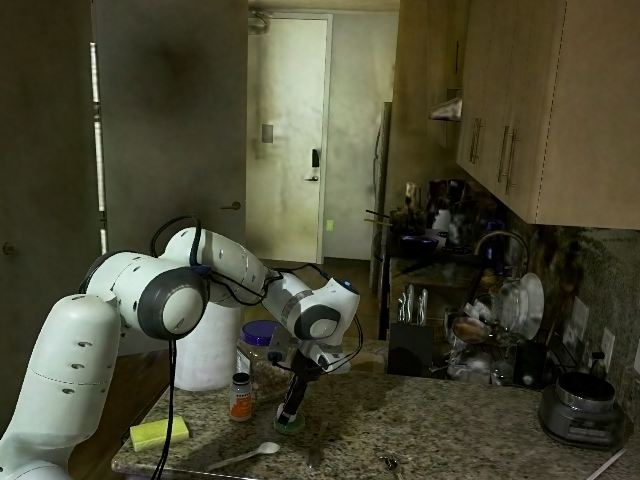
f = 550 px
The estimated depth of the small keys at (x=385, y=455) from the camera is 1.2m.
Seen from the camera, the spot at (x=18, y=285) lies at a depth of 2.6m.
In the depth comparison of the pill bottle at (x=237, y=394) and the spot at (x=490, y=366), the closer one is the pill bottle at (x=237, y=394).
As the crow flies, the spot at (x=10, y=254) to the pill bottle at (x=237, y=394) is 1.8m.
The distance from the camera to the spoon at (x=270, y=445) comes out to 1.2m.
